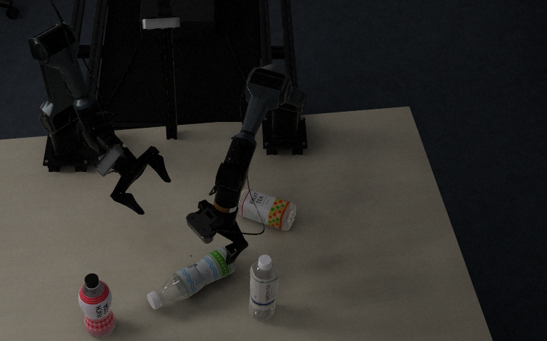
Need depth of the spot at column 538, row 323 from the camera. Give it in m.
=> about 3.0 m
the camera and the spot at column 543, row 257 less than 2 m apart?
=> no
distance camera the bottle near column 175, row 282
Give it in m.
=> about 2.1 m
